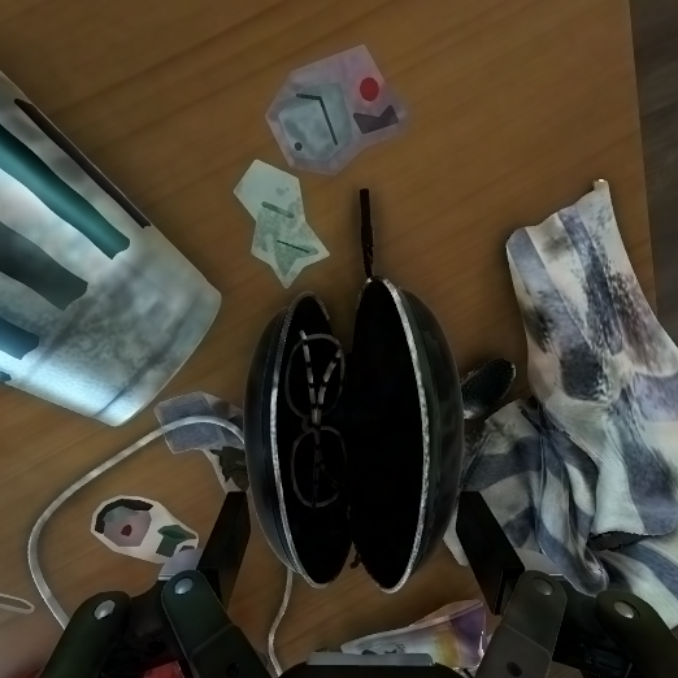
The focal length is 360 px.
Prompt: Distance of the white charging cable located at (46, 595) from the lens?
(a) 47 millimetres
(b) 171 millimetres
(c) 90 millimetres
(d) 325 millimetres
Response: (b) 171 millimetres

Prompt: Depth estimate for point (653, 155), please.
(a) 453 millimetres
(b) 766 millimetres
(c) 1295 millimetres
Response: (c) 1295 millimetres

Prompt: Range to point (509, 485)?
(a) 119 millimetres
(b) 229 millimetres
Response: (b) 229 millimetres

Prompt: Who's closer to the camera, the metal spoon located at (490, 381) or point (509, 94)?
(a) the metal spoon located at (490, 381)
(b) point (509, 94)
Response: (b) point (509, 94)

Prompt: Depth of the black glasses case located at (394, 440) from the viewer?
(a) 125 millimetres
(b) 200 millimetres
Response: (b) 200 millimetres

